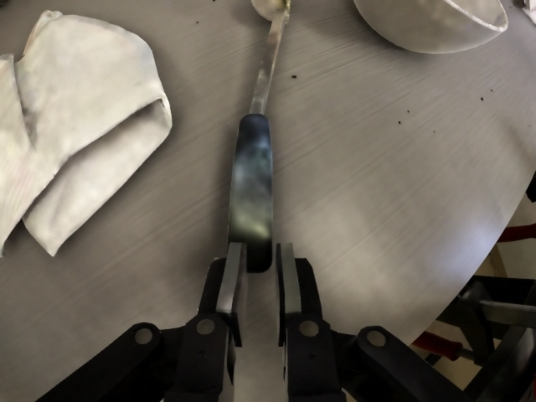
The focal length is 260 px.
The lateral correction needed for the white towel @ <51, 156> is to the left.
Aiming the end effector at the white towel @ <51, 156> requires, in the camera image, a move up.
In the pointing direction, the distance still to close between the jaws and the white towel @ <51, 156> is 0.9 cm.
